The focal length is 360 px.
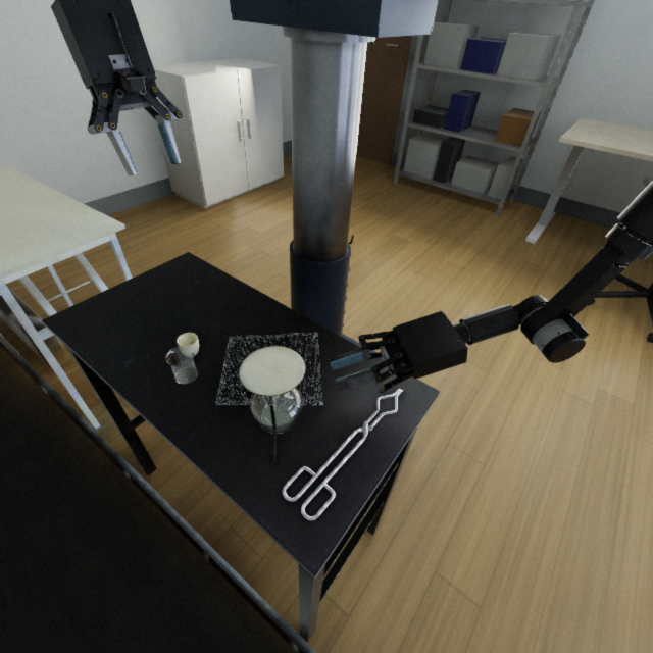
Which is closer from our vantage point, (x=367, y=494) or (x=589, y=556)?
(x=367, y=494)

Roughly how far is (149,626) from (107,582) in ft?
0.625

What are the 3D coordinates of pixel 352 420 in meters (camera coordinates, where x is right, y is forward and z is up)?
(0.048, 0.677, -0.176)

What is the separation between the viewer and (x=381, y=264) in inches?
96.49

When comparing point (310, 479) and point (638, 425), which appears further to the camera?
point (638, 425)

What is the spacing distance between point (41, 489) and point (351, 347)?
1265 millimetres

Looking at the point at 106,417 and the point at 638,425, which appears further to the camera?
the point at 638,425

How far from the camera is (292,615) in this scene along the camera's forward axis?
3.447ft

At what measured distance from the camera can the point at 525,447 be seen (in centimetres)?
148.8

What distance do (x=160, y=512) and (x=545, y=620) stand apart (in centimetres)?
124.2

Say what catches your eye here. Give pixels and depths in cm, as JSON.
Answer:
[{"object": "wire gauze", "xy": [279, 364], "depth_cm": 57.9}, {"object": "clear glass beaker", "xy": [183, 354], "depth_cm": 72.4}]

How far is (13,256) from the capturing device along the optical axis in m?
1.017

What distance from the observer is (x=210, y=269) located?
1016 mm

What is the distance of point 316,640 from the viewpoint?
101.3 cm

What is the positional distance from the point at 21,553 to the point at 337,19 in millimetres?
1620

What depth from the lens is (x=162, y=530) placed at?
1199 millimetres

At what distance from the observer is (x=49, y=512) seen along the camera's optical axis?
1.221 meters

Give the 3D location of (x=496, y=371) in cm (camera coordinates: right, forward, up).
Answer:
(83.4, 178.6, -22.3)
